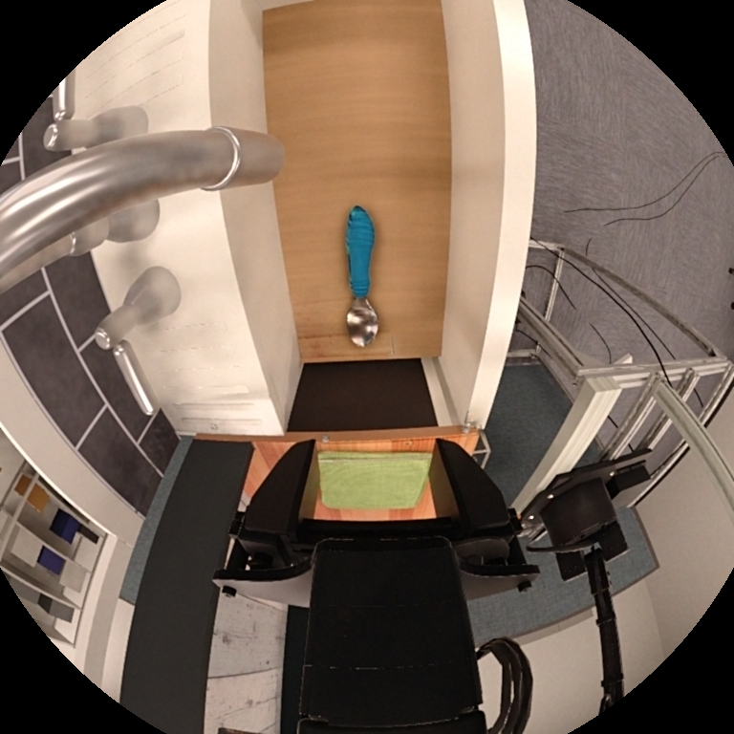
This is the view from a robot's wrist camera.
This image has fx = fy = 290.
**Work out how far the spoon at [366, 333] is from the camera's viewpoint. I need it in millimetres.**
301 millimeters

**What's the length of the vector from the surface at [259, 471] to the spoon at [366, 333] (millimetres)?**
184 millimeters

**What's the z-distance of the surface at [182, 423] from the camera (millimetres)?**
242 millimeters

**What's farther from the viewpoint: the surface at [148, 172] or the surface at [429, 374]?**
The surface at [429, 374]

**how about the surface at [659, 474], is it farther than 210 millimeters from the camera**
Yep

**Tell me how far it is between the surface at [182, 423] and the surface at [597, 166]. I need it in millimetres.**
1221 millimeters

